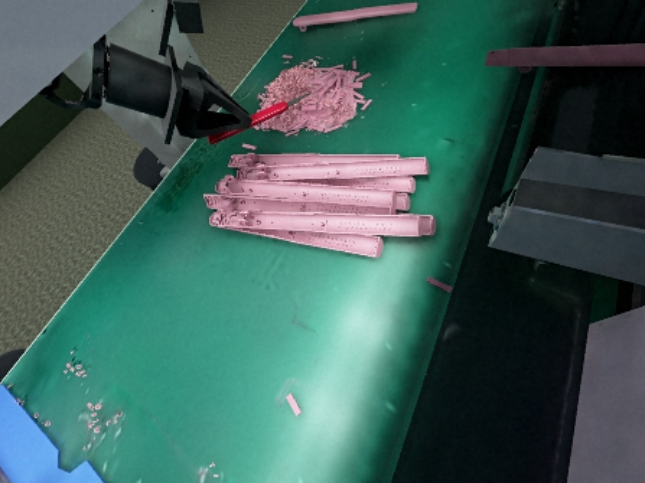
what's the real distance the long pink channel seen at column 378, row 169 to pixel column 394, row 300
Give it in inches. Reply in plain English. Looks like 7.8in.
Is distance camera to the long pink channel seen at column 378, row 169 smaller than 20in? Answer yes or no. yes
Tell me how far into the scene the pink trough seen at column 286, row 188 sits, measured from the camera. Give it in inches. Reply in plain English. Close to 17.2in.
